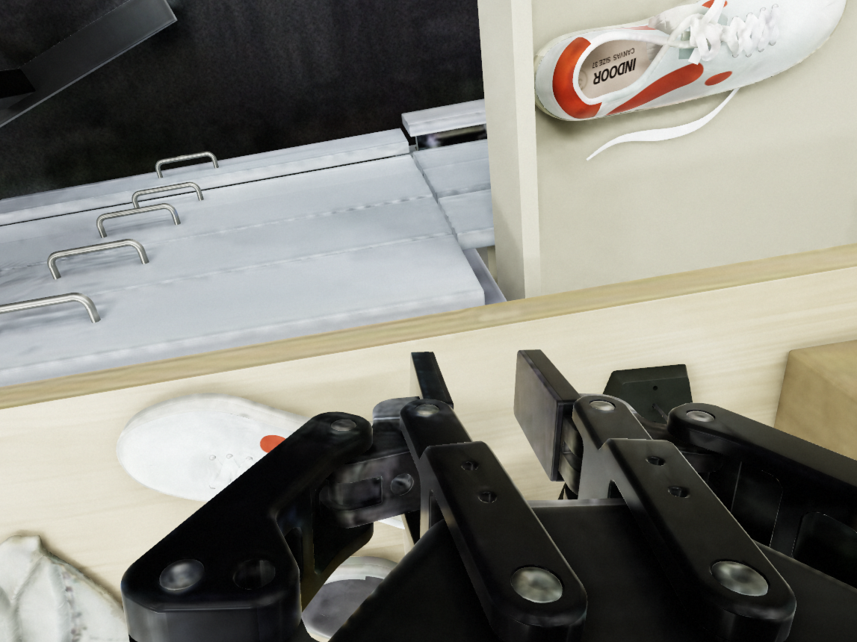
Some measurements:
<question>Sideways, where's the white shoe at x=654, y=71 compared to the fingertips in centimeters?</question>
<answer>18.7 centimeters to the right to line up with the white shoe at x=654, y=71.</answer>
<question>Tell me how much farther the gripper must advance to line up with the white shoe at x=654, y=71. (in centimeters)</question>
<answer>The white shoe at x=654, y=71 is 29.8 centimeters ahead.</answer>
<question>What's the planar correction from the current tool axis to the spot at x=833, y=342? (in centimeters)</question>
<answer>To center the spot at x=833, y=342 on the tool axis, the gripper moves 31.3 centimeters to the right and 7.1 centimeters down.</answer>
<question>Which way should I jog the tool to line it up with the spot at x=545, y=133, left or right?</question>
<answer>The spot at x=545, y=133? right.</answer>
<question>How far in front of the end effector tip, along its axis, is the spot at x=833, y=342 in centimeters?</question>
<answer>22.7 centimeters or so.</answer>
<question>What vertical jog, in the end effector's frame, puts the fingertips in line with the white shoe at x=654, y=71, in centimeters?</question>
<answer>For the arm to point straight at the white shoe at x=654, y=71, its up/down shift in gripper coordinates is 11.9 centimeters up.</answer>
